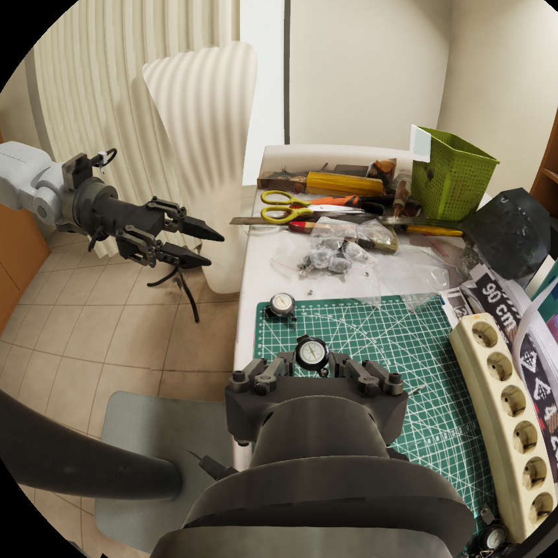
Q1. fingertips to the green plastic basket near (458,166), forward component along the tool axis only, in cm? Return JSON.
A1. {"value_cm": 12.7}

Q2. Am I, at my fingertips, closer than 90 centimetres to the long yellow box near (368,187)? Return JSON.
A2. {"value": true}

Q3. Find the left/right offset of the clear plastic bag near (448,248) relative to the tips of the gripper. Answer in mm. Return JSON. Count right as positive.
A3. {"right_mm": 251}

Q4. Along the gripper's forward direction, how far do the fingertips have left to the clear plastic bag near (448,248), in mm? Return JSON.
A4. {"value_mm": 168}

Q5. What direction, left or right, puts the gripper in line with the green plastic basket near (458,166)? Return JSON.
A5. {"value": "right"}

